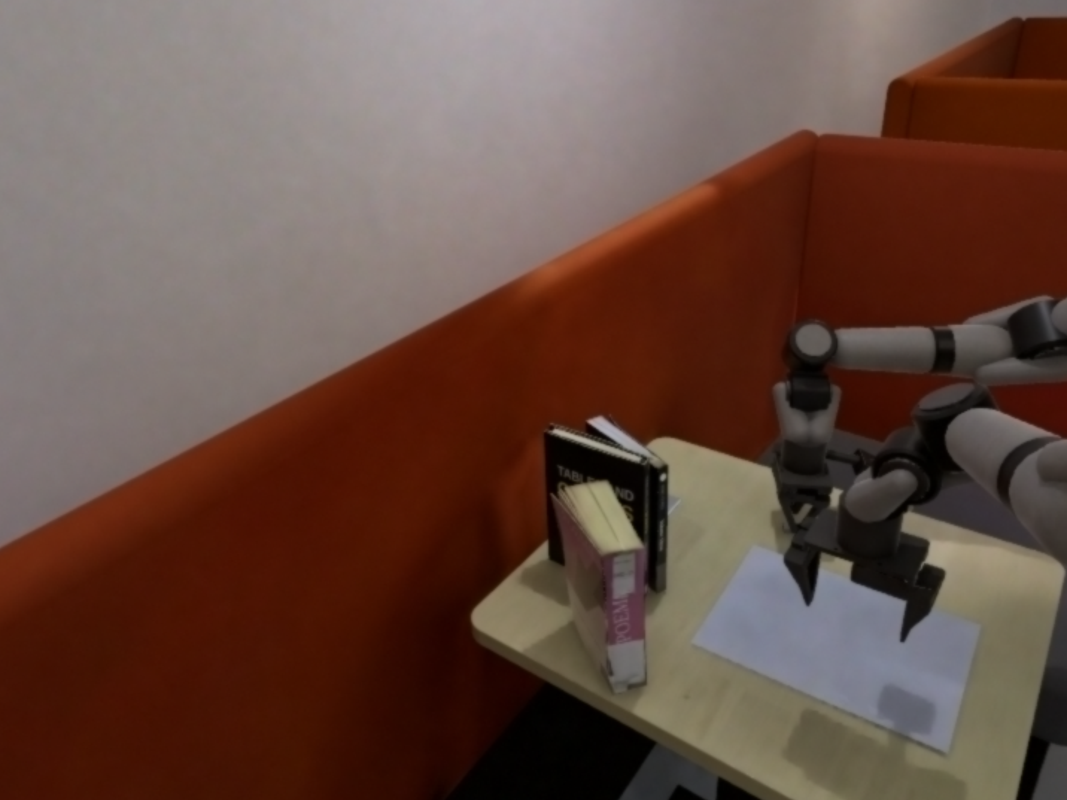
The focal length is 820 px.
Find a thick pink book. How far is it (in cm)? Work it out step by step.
Location: (598, 517)
Edges: (590, 482), (628, 690)
Apparent span = sqrt((628 - 590)^2 + (690 - 482)^2) = 211 px
Actual span: about 23.7 cm
Depth = focal length * actual span / apparent span = 820 * 23.7 / 211 = 92.1 cm
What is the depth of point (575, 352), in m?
1.160
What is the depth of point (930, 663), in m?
0.947
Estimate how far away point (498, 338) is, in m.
1.002
